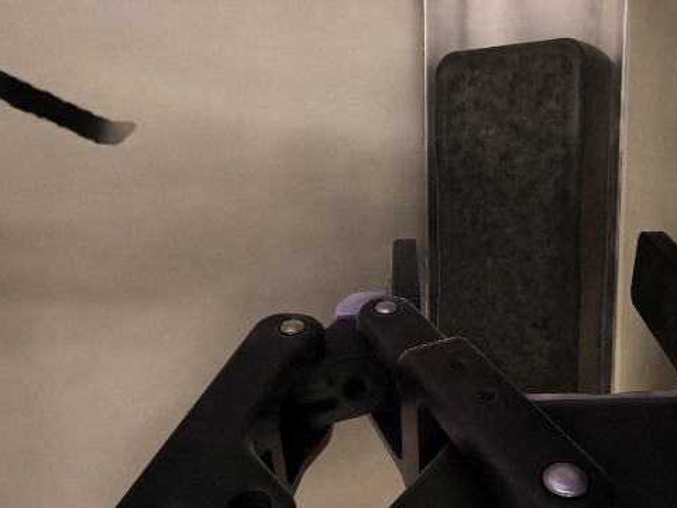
end-effector offset to point column 381, row 102: 4cm to the left, 4cm up, 3cm forward
the dark grey duster near column 545, row 103 distance to camera: 17cm
lateral and vertical fingertip move to the dark grey duster near column 545, row 103: 1cm to the right, 4cm up
planar end effector move to point column 501, row 133: 0cm to the left, 3cm up
